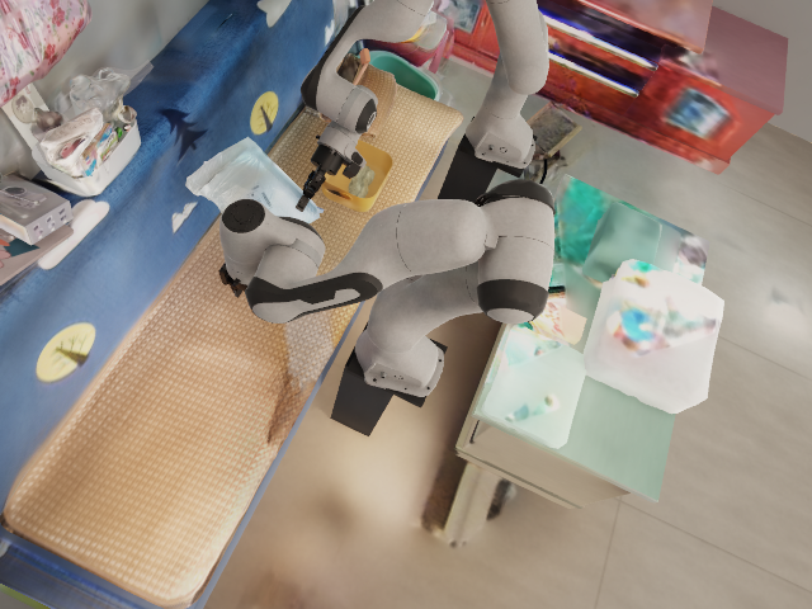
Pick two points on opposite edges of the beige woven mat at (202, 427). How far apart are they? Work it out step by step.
Actual span ≈ 48.0 cm
Endpoints: (106, 367), (267, 469)
Span in the image = √((267 - 106)² + (469 - 367)²) = 191 px
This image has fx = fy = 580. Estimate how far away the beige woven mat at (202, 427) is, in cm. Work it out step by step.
Distance = focal length × actual span / span in the image = 580 × 48.0 / 191 = 145.8 cm
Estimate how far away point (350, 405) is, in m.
1.690
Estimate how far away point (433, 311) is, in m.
1.047
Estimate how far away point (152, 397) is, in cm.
145.6
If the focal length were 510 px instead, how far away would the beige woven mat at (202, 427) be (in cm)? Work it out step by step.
Distance = focal length × actual span / span in the image = 510 × 48.0 / 191 = 128.2 cm
